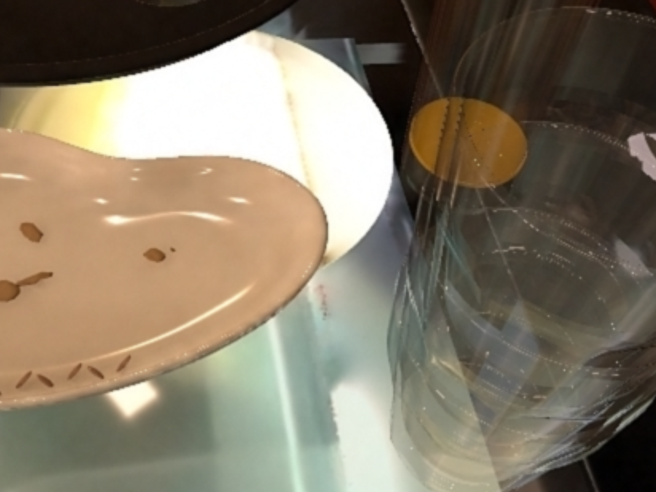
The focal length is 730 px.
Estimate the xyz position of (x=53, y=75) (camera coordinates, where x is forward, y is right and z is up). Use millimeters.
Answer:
(339, -120, 74)

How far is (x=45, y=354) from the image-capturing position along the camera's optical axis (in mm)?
261

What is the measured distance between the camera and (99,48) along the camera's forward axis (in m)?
0.380

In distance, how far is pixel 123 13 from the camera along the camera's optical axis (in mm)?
399

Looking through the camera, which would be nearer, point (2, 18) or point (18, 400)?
point (18, 400)

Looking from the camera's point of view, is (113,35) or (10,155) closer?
(10,155)

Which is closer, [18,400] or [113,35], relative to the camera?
[18,400]

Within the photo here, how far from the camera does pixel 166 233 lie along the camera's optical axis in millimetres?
299

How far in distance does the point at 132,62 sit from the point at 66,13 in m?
0.073

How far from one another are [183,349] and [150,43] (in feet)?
0.627

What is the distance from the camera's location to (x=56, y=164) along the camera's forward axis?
0.308m

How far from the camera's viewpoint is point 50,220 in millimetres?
298

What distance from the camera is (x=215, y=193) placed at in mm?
310

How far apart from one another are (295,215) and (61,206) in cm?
9.3

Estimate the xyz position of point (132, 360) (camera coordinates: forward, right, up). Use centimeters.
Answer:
(25.9, -6.8, -4.1)

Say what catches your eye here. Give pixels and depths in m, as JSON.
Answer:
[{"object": "kidney shaped plate", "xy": [45, 312], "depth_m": 0.272}, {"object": "stacked clear tumblers", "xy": [470, 452], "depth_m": 0.202}]

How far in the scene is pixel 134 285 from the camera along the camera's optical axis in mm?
283

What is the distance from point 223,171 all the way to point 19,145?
3.20 inches
